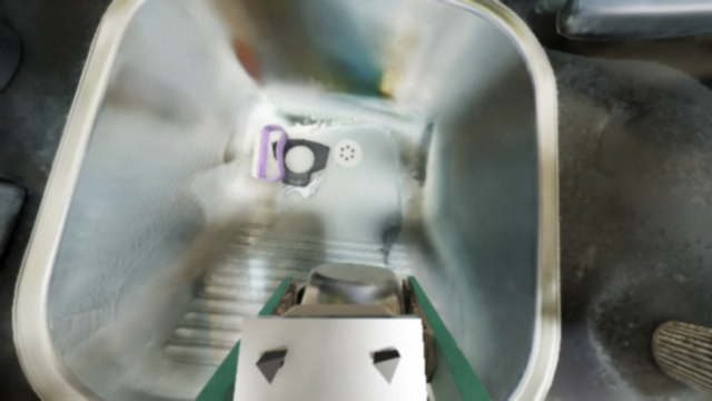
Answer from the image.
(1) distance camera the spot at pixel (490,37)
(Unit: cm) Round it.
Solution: 24
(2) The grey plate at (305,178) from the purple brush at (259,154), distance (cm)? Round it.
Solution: 9
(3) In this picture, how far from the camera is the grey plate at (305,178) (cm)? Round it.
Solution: 38
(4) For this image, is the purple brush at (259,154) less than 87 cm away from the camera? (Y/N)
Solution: Y
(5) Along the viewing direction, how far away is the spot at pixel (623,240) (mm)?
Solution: 199
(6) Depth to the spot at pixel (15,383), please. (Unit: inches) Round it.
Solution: 6
